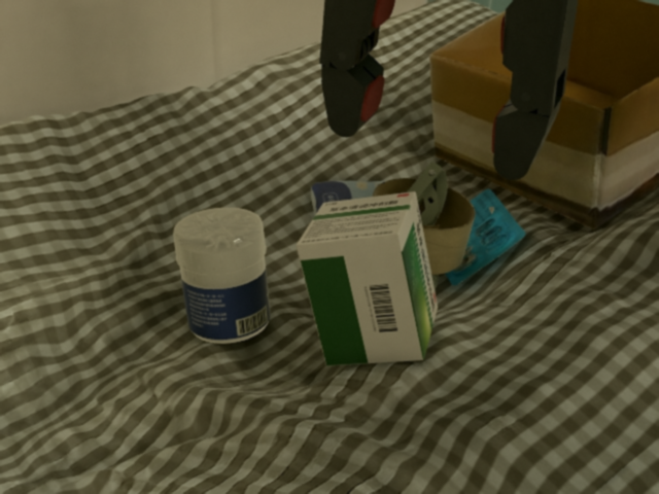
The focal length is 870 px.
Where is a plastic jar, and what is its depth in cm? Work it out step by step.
Position in the image: (223, 311)
Edges: (215, 208), (231, 342)
Apparent size = √((231 − 215)² + (342 − 208)²) = 135 px
Real size ≈ 9.7 cm
Depth = focal length × real size ÷ apparent size = 870 × 9.7 ÷ 135 = 62.5 cm
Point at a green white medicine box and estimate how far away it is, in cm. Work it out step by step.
Position in the image: (368, 273)
Edges: (352, 199), (383, 362)
Apparent size = √((383 − 352)² + (362 − 199)²) = 166 px
Real size ≈ 11.1 cm
Depth = focal length × real size ÷ apparent size = 870 × 11.1 ÷ 166 = 58.2 cm
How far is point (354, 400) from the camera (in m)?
0.542
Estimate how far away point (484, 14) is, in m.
1.019
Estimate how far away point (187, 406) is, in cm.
55.0
